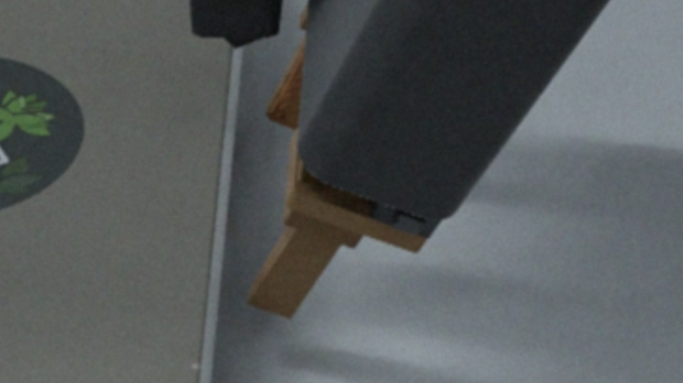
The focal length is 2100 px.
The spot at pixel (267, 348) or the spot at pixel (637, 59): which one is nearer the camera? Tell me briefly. Going with the spot at pixel (267, 348).
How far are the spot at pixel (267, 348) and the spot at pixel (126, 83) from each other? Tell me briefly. Around 3.7 in, point to point.
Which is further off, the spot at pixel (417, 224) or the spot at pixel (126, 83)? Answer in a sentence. The more distant is the spot at pixel (126, 83).
